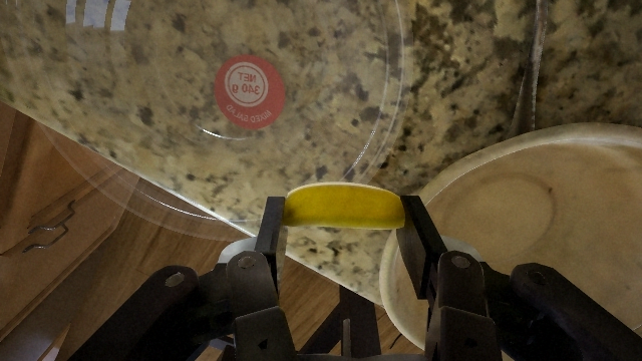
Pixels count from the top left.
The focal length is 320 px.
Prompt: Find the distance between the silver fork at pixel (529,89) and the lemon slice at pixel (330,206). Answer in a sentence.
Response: Measured point to point, the silver fork at pixel (529,89) and the lemon slice at pixel (330,206) are 0.173 metres apart.

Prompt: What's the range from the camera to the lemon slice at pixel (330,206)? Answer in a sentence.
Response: The depth at the lemon slice at pixel (330,206) is 0.122 metres.

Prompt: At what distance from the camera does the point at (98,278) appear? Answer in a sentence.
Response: The depth at the point at (98,278) is 1.549 metres.

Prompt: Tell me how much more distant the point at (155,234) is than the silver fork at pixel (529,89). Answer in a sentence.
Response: Relative to the silver fork at pixel (529,89), the point at (155,234) is further back by 1.210 metres.

